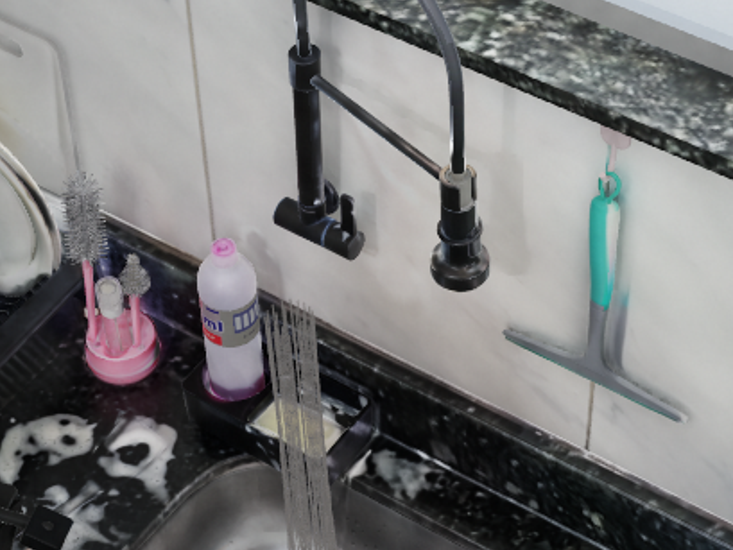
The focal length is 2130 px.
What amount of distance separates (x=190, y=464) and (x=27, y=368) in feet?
0.838

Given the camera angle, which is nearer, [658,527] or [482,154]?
[482,154]

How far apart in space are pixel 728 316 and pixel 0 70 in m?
0.946

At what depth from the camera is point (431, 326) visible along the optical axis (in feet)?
7.610

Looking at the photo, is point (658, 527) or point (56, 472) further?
point (56, 472)

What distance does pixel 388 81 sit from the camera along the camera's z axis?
2.103 m

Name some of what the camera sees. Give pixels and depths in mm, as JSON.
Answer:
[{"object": "bottle brush", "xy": [94, 244], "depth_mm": 2415}, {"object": "squeegee", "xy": [592, 362], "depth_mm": 2159}]

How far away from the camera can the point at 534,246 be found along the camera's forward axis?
2.128 m

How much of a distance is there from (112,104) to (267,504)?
50.2 centimetres

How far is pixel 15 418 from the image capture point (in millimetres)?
2498

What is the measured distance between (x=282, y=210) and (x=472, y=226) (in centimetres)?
32.0

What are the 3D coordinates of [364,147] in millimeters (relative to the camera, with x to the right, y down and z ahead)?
(-2, -131, 2191)

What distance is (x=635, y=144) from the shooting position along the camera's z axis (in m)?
1.951

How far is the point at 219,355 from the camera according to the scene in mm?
2384

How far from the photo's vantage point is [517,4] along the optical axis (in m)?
2.029

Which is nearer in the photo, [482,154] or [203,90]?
[482,154]

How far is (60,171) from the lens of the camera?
2.553m

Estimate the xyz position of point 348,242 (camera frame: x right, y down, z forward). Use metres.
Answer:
(-0.019, -0.034, 2.212)
